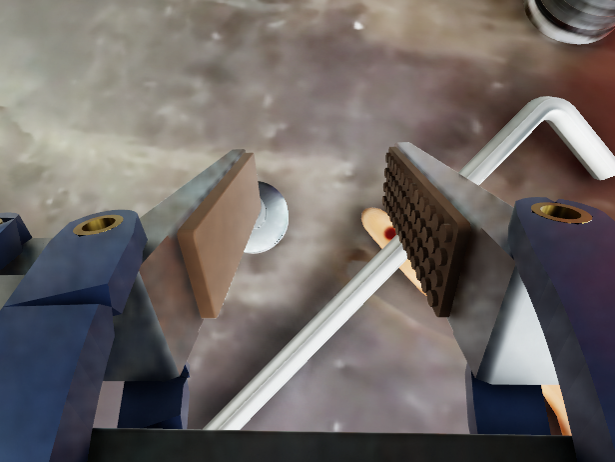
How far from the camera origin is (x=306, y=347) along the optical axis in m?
0.122

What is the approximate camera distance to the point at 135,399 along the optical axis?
0.047m

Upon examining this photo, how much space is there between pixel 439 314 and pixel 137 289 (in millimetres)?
51

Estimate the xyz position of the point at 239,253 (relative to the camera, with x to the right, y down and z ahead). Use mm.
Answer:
(-18, 6, 76)

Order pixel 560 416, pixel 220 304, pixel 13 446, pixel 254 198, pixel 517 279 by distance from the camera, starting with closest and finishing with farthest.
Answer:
pixel 13 446 < pixel 517 279 < pixel 220 304 < pixel 254 198 < pixel 560 416

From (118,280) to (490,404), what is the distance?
52 millimetres

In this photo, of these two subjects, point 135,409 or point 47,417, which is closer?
point 47,417

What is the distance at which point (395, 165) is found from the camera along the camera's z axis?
0.081 m

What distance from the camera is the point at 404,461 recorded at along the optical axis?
19mm

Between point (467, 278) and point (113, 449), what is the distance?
0.161ft

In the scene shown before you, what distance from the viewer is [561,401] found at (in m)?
0.120

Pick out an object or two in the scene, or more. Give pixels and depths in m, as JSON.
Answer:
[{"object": "silver allen wrench", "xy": [307, 341], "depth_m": 0.122}]

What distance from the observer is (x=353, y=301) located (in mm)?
124

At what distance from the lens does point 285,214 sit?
0.141 m

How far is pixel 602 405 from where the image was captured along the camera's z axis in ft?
0.055

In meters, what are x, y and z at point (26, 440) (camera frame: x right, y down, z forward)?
(-0.016, 0.012, 0.016)

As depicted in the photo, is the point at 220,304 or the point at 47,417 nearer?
the point at 47,417

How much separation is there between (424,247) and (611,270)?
0.035 m
